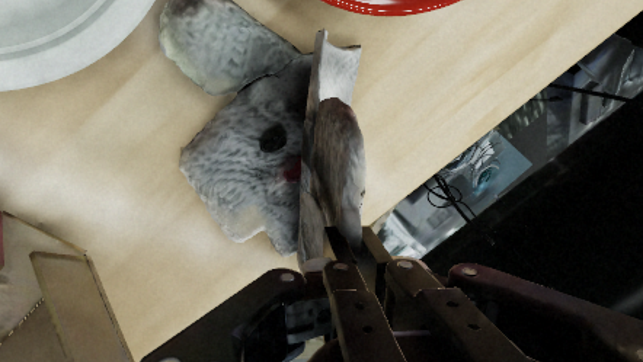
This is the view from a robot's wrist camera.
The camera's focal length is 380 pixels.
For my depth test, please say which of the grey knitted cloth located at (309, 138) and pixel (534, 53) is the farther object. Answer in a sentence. Out of the grey knitted cloth located at (309, 138) and pixel (534, 53), the one further from the camera is pixel (534, 53).
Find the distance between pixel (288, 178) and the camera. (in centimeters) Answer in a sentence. Along the camera's viewing axis, pixel (288, 178) is 25.2 cm out.
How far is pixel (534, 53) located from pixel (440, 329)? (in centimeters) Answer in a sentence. Measured point to point, pixel (534, 53) and pixel (440, 329) are 29.0 cm apart.
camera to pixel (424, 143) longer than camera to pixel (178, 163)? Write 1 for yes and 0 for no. 1
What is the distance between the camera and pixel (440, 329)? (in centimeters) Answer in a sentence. Pixel (440, 329) is at a depth of 9.1 cm.
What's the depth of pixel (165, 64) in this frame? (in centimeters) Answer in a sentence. The picture puts pixel (165, 64) at a depth of 18.0 cm.
